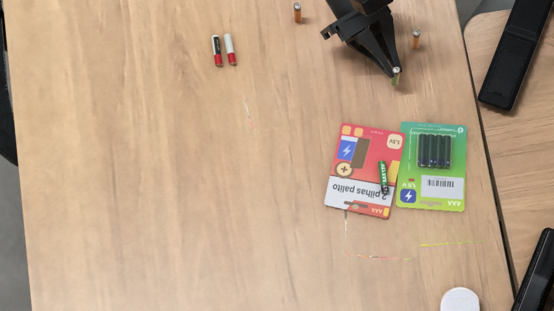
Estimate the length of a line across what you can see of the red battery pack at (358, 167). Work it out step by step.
True span ~ 8.6 cm
Opposite edges: (332, 162), (396, 176)
Span in the image = sqrt((396 - 332)**2 + (176 - 162)**2) = 66 px
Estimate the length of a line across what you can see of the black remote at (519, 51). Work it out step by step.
True span ~ 4.9 cm
Opposite edges: (498, 43), (532, 57)
Span in the image = sqrt((532 - 498)**2 + (57 - 43)**2) = 37 px
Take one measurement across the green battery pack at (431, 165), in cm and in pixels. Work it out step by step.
True span ~ 8.6 cm
Opposite edges: (399, 164), (465, 168)
Span in the image = sqrt((465 - 399)**2 + (168 - 164)**2) = 66 px
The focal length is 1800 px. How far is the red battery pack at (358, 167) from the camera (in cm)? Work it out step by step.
Distance from the camera = focal length * true span / span in the image = 1800 * 8.6 / 66 = 234.5 cm
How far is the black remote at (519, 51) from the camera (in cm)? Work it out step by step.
Distance from the camera = focal length * true span / span in the image = 1800 * 4.9 / 37 = 238.4 cm
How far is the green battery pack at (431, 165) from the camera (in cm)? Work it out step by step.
Distance from the camera = focal length * true span / span in the image = 1800 * 8.6 / 66 = 234.5 cm
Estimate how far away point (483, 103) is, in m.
2.392
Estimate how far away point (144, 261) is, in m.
2.343
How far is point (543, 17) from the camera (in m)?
2.412
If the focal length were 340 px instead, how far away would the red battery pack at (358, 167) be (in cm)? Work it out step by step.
Distance from the camera = focal length * true span / span in the image = 340 * 8.6 / 66 = 44.3 cm
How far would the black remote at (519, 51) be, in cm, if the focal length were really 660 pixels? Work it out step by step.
Distance from the camera = focal length * true span / span in the image = 660 * 4.9 / 37 = 87.4 cm
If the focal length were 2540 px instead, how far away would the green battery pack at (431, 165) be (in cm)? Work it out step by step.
Distance from the camera = focal length * true span / span in the image = 2540 * 8.6 / 66 = 331.0 cm
